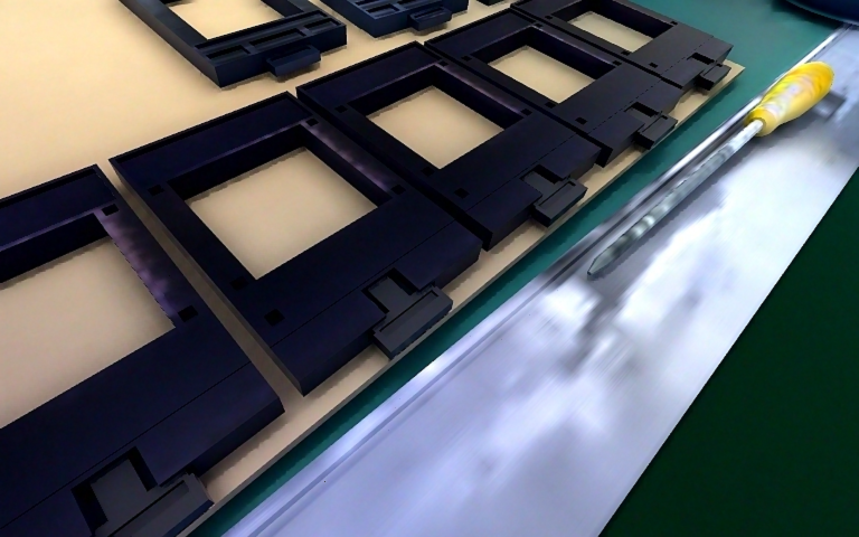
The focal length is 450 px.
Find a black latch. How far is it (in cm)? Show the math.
Position in the image: (285, 66)
Opposite edges: (266, 68), (319, 50)
Apparent size = sqrt((319 - 266)**2 + (68 - 50)**2) = 56 px
True size ~ 2.0 cm
Distance from the camera = focal length * true size / apparent size = 450 * 2.0 / 56 = 16.1 cm
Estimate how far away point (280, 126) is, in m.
0.129
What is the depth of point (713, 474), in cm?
10.0
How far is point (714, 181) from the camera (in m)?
0.150
